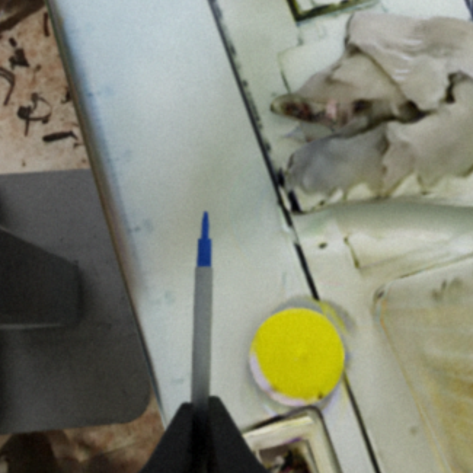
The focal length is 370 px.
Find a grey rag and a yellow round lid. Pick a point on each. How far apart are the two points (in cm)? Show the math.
Grey rag: pixel (451, 80), depth ≈ 22.6 cm
Yellow round lid: pixel (294, 376), depth ≈ 21.2 cm
Difference in the image plane ≈ 20.2 cm
Depth difference = 22.6 − 21.2 = 1.4 cm
Distance = √(difference in the image plane² + depth difference²) = √(20.2² + 1.4²) = 20.2 cm
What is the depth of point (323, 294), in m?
0.233
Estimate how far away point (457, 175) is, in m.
0.222
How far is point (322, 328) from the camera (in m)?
0.216
